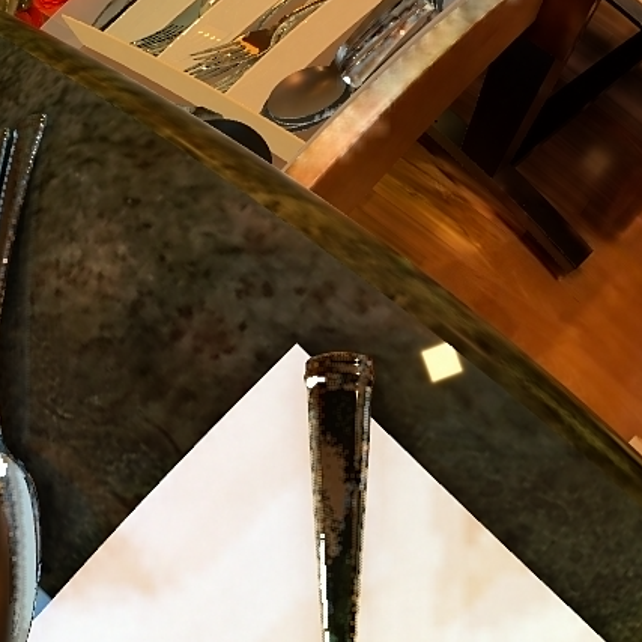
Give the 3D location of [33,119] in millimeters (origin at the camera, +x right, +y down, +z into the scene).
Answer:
(-114, -82, 157)

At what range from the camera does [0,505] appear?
12.8 centimetres

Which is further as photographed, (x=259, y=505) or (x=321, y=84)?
(x=321, y=84)

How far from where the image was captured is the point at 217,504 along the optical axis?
12.7cm

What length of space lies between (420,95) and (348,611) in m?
0.28

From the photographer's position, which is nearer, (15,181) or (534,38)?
(15,181)

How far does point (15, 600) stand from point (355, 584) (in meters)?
0.11

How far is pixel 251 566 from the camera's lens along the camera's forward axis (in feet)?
0.40

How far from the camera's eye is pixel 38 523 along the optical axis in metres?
0.12

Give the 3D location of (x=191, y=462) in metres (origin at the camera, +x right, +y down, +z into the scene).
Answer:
(-0.037, 0.039, 0.129)

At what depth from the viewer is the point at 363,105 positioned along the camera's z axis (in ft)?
0.81

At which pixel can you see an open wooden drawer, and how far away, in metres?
[334,170], 0.251 metres

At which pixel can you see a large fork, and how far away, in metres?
(178,27), 0.339 metres

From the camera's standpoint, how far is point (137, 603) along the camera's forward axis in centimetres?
12.3

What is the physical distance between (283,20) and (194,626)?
373 mm

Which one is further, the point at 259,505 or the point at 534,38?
the point at 534,38

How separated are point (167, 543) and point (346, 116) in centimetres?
22.1

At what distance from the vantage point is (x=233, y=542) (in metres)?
0.12

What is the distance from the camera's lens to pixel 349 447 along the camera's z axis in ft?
0.34
